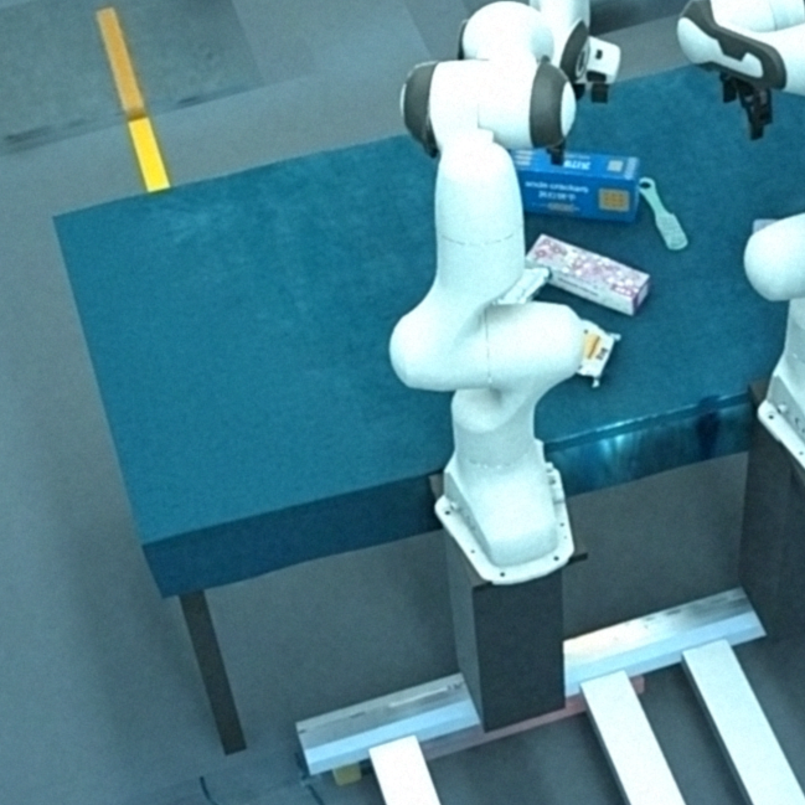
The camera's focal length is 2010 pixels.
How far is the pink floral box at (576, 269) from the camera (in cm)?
316.1
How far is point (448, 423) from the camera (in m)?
3.016
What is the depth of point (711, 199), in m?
3.271
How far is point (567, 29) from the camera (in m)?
2.872
